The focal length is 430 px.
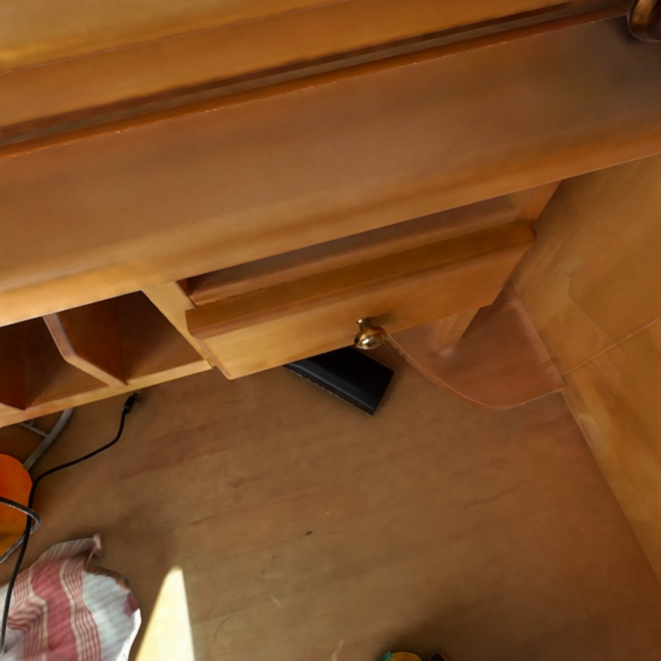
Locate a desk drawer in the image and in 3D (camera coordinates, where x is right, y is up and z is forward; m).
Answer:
(244,347), at (-0.053, -0.010, 0.265)

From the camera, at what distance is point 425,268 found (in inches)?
9.79

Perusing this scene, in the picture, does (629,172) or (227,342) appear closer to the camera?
(227,342)

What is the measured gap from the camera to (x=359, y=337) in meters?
0.269

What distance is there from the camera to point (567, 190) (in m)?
0.360

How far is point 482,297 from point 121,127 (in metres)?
0.263

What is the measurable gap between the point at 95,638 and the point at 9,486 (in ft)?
0.519

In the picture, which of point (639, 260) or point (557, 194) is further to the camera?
point (557, 194)

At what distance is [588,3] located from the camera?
0.370 ft

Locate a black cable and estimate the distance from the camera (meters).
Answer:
[125,410], 0.435 meters

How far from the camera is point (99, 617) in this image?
353mm

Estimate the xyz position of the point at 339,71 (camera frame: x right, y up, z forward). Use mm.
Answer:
(2, 60, 100)

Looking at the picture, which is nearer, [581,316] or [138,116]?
[138,116]

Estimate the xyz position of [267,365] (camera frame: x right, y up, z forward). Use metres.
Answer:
(-0.045, -0.025, 0.303)

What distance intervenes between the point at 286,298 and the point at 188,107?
0.491 feet

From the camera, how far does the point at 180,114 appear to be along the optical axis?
96 mm

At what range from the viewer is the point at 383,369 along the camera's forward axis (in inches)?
17.57

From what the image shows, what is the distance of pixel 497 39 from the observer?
10.2 centimetres

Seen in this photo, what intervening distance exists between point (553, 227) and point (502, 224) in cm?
16.9
